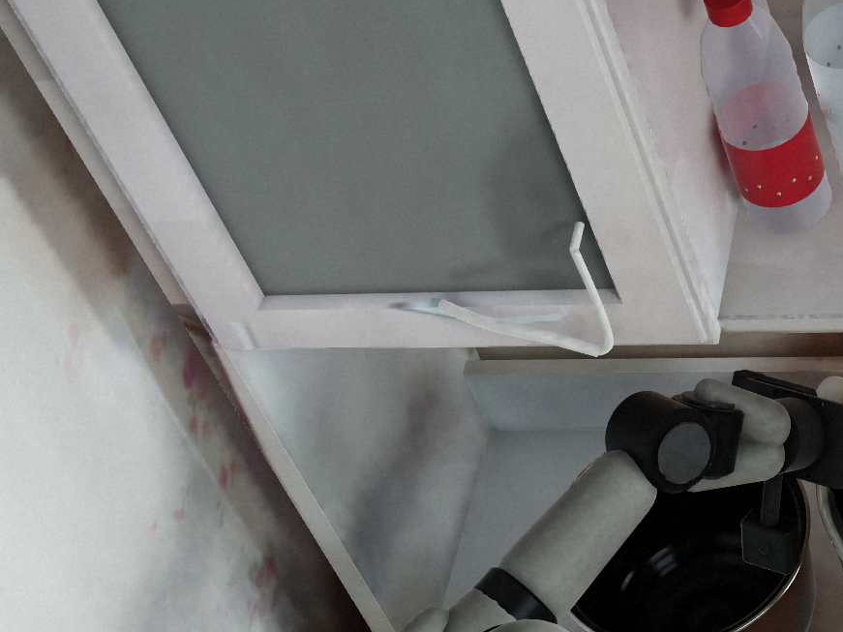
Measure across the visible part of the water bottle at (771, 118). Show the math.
Physical size ≈ 6.3 cm
Edges: (720, 134), (809, 107)
Size in pixels = √((809 - 720)² + (134 - 107)²) = 93 px
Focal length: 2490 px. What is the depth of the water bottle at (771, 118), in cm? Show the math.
Distance = focal length · physical size / size in pixels = 2490 · 6.3 / 93 = 168.7 cm
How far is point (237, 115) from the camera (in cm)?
163.5
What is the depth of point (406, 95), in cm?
158.5
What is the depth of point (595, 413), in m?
2.318
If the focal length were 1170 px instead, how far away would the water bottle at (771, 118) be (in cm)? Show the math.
Distance = focal length · physical size / size in pixels = 1170 · 6.3 / 93 = 79.3 cm
